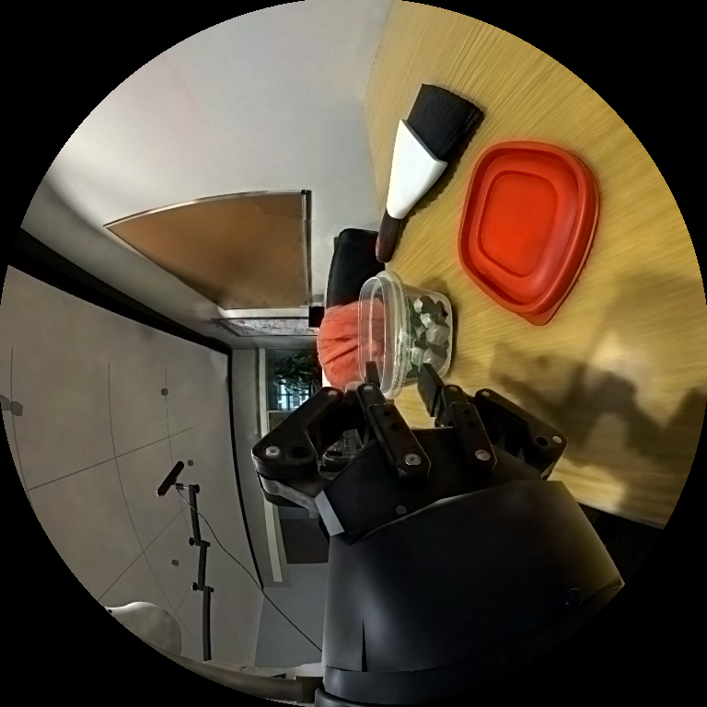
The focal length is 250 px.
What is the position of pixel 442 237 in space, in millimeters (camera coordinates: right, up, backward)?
(91, 120, -222)

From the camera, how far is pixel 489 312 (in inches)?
6.52

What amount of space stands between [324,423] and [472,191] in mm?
195

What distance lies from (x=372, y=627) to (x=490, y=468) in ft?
0.200

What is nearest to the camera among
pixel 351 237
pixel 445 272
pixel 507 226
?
pixel 507 226

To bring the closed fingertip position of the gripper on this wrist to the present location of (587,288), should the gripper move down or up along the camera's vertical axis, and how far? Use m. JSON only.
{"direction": "up", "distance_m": 0.047}

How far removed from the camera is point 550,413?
0.108 metres

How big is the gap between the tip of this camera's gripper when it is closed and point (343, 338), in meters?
0.459

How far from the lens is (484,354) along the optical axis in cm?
17.4

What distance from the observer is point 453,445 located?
0.281 ft

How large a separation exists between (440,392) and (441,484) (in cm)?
7.0

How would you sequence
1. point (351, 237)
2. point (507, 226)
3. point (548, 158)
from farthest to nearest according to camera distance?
point (351, 237)
point (507, 226)
point (548, 158)

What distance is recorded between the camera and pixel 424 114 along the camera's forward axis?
16.9 cm

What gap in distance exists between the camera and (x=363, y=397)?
0.115 metres

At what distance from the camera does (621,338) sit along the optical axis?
6.3 centimetres

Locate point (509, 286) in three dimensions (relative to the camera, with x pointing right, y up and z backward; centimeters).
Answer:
(10.0, 4.3, -13.2)

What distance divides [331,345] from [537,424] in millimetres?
552

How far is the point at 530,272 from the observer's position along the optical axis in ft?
0.374

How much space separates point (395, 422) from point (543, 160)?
0.166 meters

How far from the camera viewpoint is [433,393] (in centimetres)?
13.9

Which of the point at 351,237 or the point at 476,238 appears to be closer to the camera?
the point at 476,238

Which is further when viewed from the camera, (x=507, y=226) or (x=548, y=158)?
(x=507, y=226)

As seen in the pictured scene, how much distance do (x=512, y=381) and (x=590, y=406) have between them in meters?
0.064

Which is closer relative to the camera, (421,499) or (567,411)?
(421,499)

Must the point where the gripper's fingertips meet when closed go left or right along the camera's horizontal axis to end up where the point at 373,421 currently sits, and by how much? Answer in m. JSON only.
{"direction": "left", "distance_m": 0.022}

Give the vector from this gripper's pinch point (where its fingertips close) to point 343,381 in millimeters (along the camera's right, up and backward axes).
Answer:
(-54, -54, -422)

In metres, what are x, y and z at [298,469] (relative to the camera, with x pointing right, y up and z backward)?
(-0.018, -0.038, -0.073)
